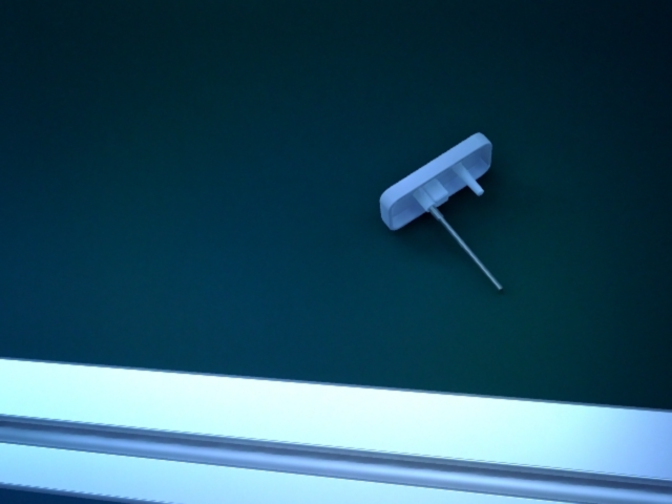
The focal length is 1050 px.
The z-distance from the camera to point 567,286 is 32.7 cm.
Out of point 615,300 and point 152,218, the one further from the camera is point 152,218.
The estimated distance from point 646,63 to point 152,218 is 18.6 cm.
